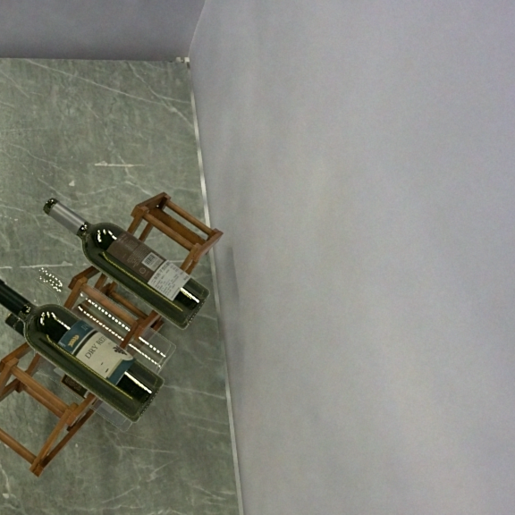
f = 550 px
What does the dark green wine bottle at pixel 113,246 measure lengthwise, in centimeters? 29.3 centimeters.
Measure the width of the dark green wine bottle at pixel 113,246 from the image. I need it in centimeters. 7.3 centimeters.
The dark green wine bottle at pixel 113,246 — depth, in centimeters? 83.0 centimeters.
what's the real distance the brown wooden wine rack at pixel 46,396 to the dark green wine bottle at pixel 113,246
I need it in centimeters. 23.4 centimeters.
